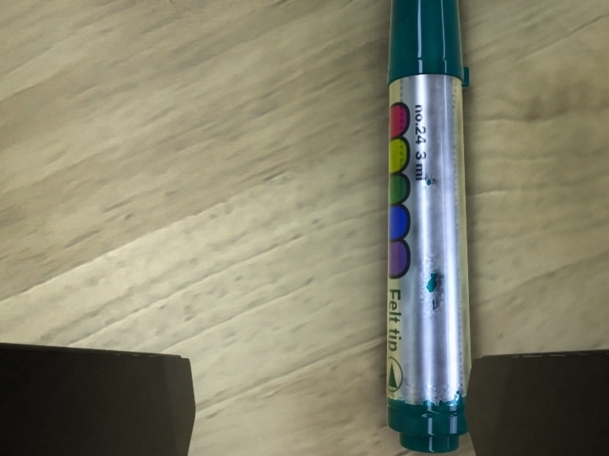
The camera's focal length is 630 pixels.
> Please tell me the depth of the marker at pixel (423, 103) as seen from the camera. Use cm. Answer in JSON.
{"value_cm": 15}
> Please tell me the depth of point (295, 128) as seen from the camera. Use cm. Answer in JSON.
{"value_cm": 17}
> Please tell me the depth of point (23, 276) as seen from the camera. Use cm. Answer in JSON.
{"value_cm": 17}
